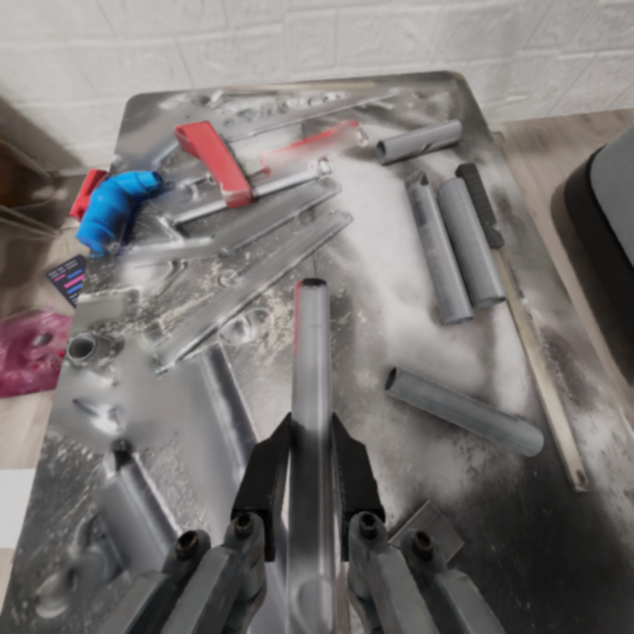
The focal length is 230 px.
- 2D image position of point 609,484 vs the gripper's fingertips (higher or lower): lower
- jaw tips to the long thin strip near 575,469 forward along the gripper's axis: 2.4 centimeters
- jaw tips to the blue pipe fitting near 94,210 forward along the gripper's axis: 10.7 centimeters
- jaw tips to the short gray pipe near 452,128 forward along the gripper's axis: 16.9 centimeters
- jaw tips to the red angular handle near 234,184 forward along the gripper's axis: 13.2 centimeters
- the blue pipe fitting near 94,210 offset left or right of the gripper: left: 19.5 centimeters
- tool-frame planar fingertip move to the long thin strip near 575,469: right: 18.6 centimeters / down: 5.9 centimeters
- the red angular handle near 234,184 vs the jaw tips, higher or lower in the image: higher
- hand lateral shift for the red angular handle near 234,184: left: 7.8 centimeters
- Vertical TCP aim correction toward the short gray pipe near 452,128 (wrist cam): up
